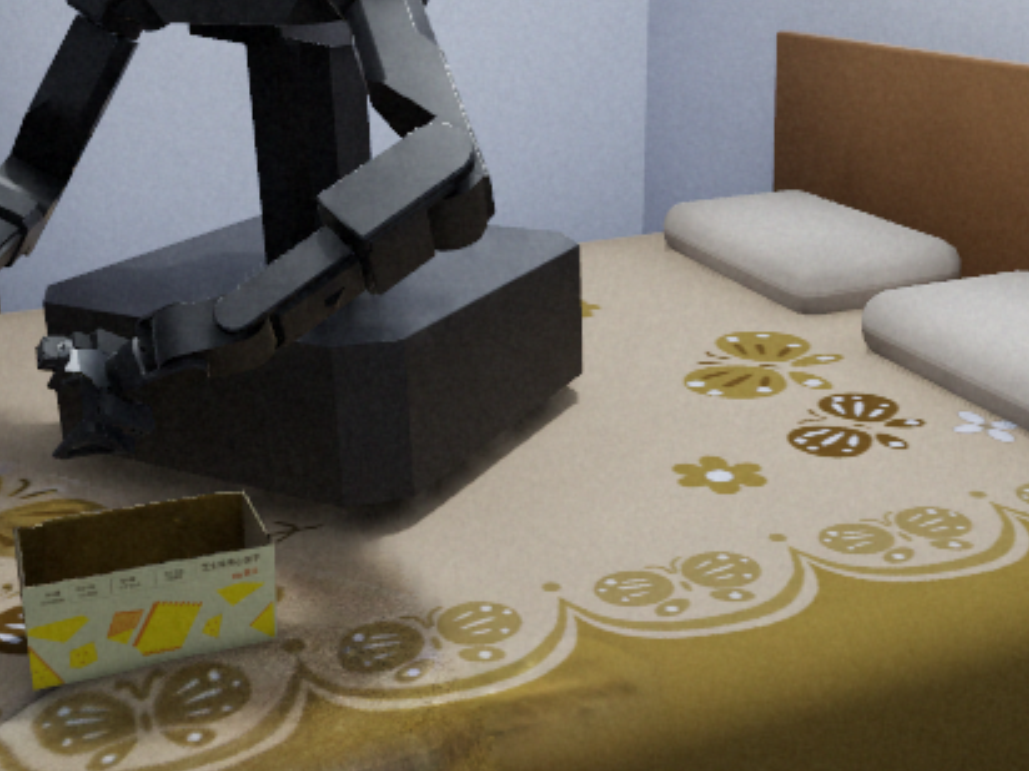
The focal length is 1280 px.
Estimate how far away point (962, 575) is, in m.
1.447
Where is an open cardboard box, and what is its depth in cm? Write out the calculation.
Position in the image: (171, 600)
Endpoints: (22, 608), (274, 558)
Size in the image = √((274 − 22)² + (608 − 558)²) = 257 px
Actual size ≈ 24.3 cm
Depth = focal length × actual size ÷ size in the image = 1280 × 24.3 ÷ 257 = 121.0 cm
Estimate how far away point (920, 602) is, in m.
1.393
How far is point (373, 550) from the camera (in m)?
1.534
